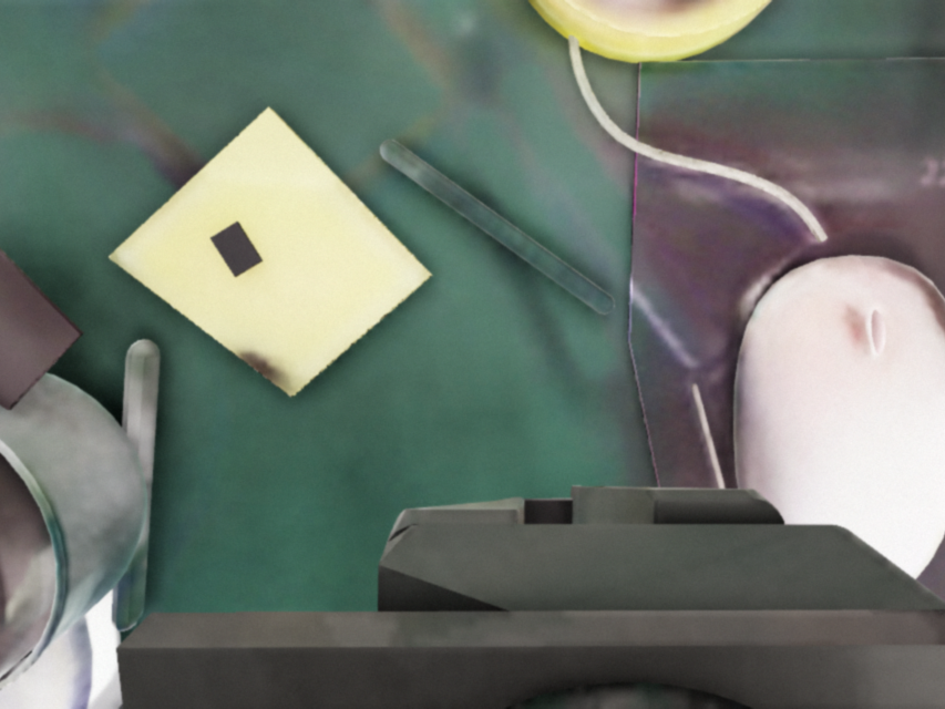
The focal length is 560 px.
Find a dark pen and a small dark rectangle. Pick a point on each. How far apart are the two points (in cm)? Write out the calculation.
Dark pen: pixel (471, 204), depth ≈ 18.2 cm
Small dark rectangle: pixel (239, 258), depth ≈ 18.6 cm
Offset in the image plane ≈ 7.9 cm
Depth offset = 18.6 - 18.2 = 0.4 cm
Total distance = √(offset in the image plane² + depth offset²) = √(7.9² + 0.4²) = 7.9 cm
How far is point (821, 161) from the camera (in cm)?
18.4
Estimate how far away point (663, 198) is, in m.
0.186
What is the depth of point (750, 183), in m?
0.181
